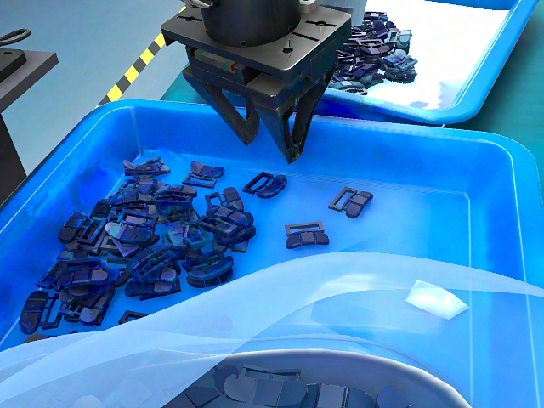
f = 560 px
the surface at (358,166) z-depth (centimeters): 41.6
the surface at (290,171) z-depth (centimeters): 43.0
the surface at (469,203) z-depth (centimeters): 39.5
